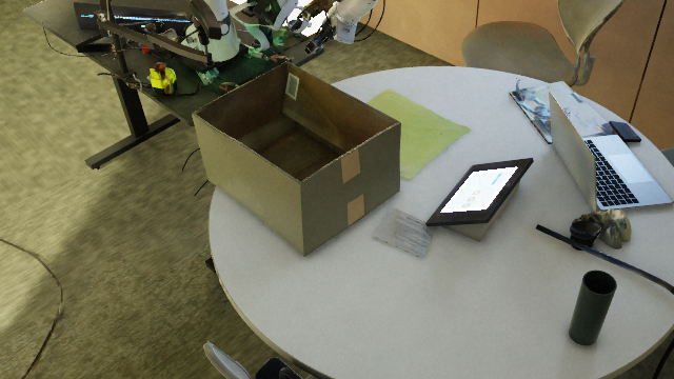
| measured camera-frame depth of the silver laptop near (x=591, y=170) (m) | 1.77 |
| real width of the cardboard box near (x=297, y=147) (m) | 0.54 |
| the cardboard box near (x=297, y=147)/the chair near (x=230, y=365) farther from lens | cardboard box |
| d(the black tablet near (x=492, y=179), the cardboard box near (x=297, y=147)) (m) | 0.62 |
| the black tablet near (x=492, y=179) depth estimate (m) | 1.88 |
